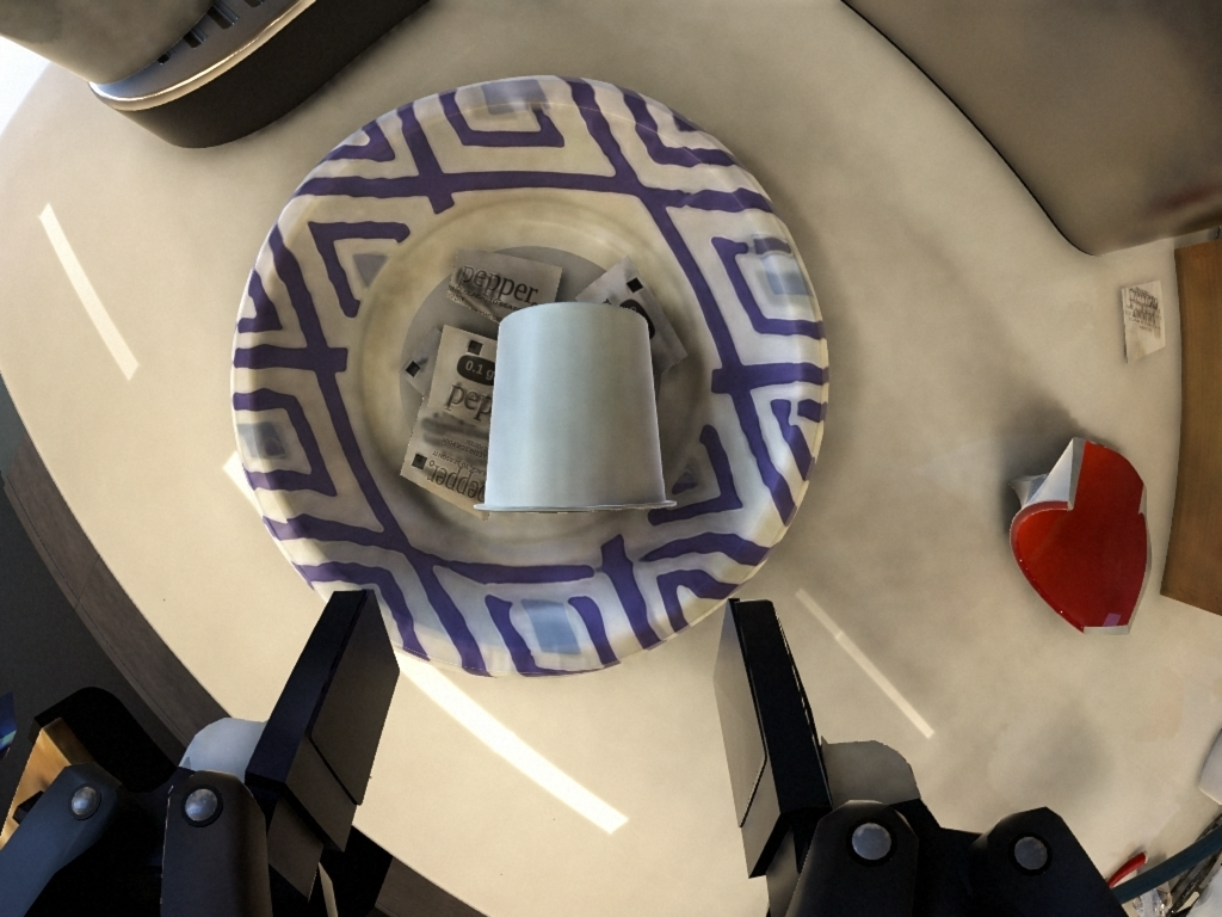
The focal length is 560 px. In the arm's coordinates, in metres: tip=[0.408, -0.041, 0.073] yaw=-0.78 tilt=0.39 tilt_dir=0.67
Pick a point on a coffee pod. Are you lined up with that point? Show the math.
Coffee pod: pixel (576, 412)
Going straight down, the gripper lands at: (567, 538)
Error right in the image: about 0.003 m
Error up in the image: about 0.035 m
Image right, in the arm's axes = (cos(yaw), sin(yaw)) = (cos(-0.78), sin(-0.78)) = (0.711, -0.703)
Image up, in the arm's axes = (-sin(yaw), cos(yaw)) = (0.703, 0.711)
Move = error right * image right + error up * image up = 0.003 * (0.711, -0.703) + 0.035 * (0.703, 0.711) = (0.027, 0.023) m
Target = tip + move = (0.408, -0.041) + (0.027, 0.023) = (0.435, -0.018) m
Distance to move = sqrt(0.027^2 + 0.023^2) = 0.035 m
Lined up (within 0.02 m)? 0.035 >= 0.02, so no
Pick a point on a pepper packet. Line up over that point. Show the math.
Pepper packet: pixel (491, 285)
Going straight down, the gripper lands at: (567, 538)
Error right in the image: about -0.022 m
Error up in the image: about 0.072 m
Image right, in the arm's axes = (cos(yaw), sin(yaw)) = (cos(-0.78), sin(-0.78)) = (0.711, -0.703)
Image up, in the arm's axes = (-sin(yaw), cos(yaw)) = (0.703, 0.711)
Move = error right * image right + error up * image up = -0.022 * (0.711, -0.703) + 0.072 * (0.703, 0.711) = (0.035, 0.067) m
Target = tip + move = (0.408, -0.041) + (0.035, 0.067) = (0.443, 0.026) m
Distance to move = sqrt(0.035^2 + 0.067^2) = 0.076 m
Lined up before the move (within 0.02 m)? 0.076 >= 0.02, so no
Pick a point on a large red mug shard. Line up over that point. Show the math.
Large red mug shard: pixel (1096, 486)
Going straight down, the gripper lands at: (567, 538)
Error right in the image: about 0.209 m
Error up in the image: about 0.010 m
Image right, in the arm's axes = (cos(yaw), sin(yaw)) = (cos(-0.78), sin(-0.78)) = (0.711, -0.703)
Image up, in the arm's axes = (-sin(yaw), cos(yaw)) = (0.703, 0.711)
Move = error right * image right + error up * image up = 0.209 * (0.711, -0.703) + 0.010 * (0.703, 0.711) = (0.156, -0.140) m
Target = tip + move = (0.408, -0.041) + (0.156, -0.140) = (0.564, -0.181) m
Distance to move = sqrt(0.156^2 + (-0.140)^2) = 0.210 m
Lined up before the move (within 0.02 m)? 0.210 >= 0.02, so no
